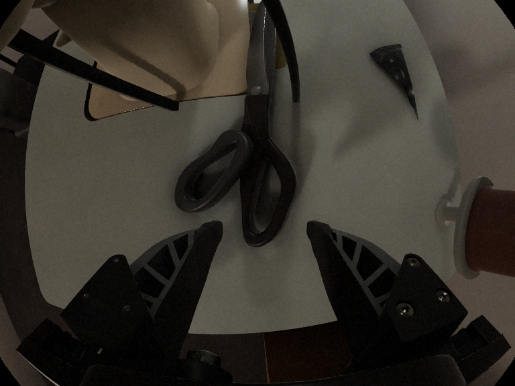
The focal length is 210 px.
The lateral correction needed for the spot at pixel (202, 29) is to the left.
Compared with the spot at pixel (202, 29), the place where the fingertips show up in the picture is lower.
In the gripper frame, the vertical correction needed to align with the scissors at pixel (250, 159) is 38 millimetres up.
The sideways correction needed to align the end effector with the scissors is 7 millimetres to the left.
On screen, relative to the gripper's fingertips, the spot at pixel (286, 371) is lower.
